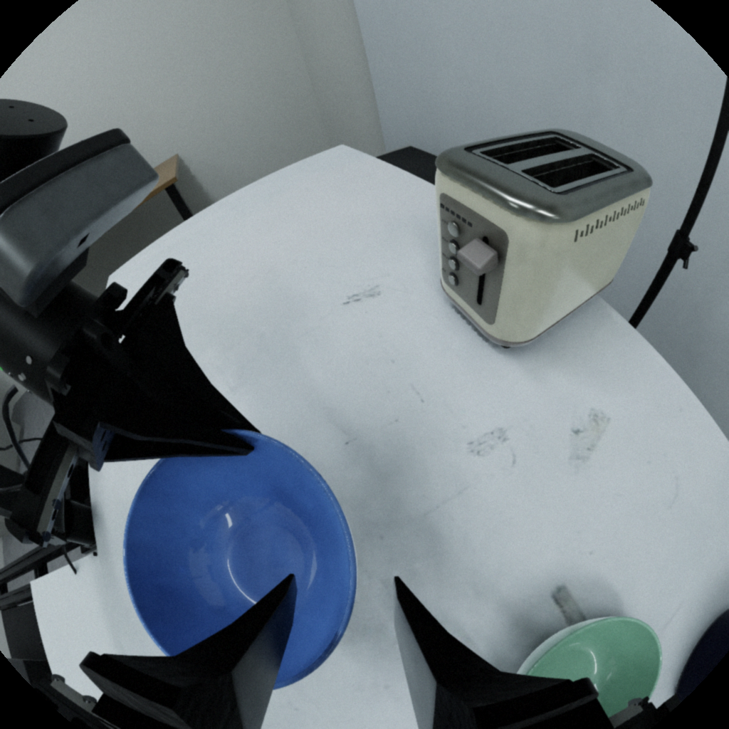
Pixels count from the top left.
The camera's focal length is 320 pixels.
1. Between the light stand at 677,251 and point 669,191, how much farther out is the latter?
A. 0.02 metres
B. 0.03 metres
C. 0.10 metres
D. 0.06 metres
C
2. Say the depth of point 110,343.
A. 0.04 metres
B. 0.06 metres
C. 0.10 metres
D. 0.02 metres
C
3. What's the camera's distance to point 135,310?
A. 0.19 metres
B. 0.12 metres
B
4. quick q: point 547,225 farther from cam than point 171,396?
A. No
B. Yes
B
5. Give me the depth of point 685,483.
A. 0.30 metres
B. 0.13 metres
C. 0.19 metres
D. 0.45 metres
C
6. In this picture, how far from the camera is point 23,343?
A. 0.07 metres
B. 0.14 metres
A
